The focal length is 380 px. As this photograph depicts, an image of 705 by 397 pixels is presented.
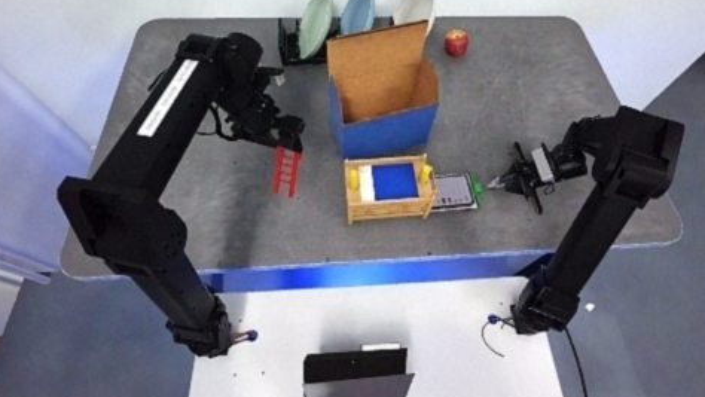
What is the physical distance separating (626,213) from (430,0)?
0.724 m

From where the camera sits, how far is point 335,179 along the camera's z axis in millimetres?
900

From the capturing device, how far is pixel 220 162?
917 millimetres

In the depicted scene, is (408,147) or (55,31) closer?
(408,147)

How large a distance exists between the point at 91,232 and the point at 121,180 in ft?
0.223

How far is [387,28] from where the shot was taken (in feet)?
2.328

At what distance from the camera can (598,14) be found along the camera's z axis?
115.3cm

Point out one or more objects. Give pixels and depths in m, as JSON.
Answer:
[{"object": "bunk bed", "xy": [405, 188], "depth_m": 0.795}, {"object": "box", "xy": [399, 103], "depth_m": 0.964}, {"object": "green plate", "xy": [310, 36], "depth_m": 1.046}]

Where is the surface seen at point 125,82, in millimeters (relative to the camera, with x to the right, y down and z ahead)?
(-602, -317, 1017)

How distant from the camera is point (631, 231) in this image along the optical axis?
84.8 cm

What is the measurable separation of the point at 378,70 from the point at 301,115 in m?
0.253

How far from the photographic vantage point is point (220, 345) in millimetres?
677

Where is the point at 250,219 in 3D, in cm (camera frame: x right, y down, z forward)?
(-22.1, 3.9, 85.9)

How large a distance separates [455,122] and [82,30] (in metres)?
1.164

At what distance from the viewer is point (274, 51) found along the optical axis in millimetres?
1070

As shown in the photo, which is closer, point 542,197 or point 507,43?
point 542,197

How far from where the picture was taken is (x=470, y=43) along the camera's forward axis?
1092mm
